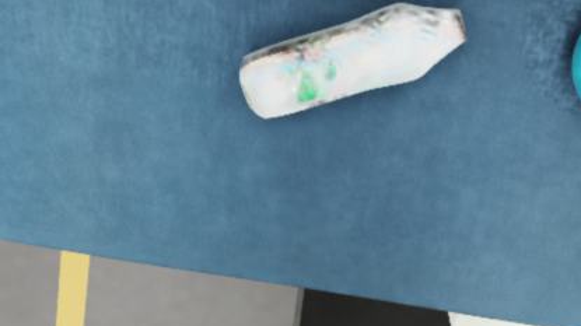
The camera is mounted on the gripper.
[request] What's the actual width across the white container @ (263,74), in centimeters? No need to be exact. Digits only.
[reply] 4
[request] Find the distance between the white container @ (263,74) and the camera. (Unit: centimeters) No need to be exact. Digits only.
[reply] 41
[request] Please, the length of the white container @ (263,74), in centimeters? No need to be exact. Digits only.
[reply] 12
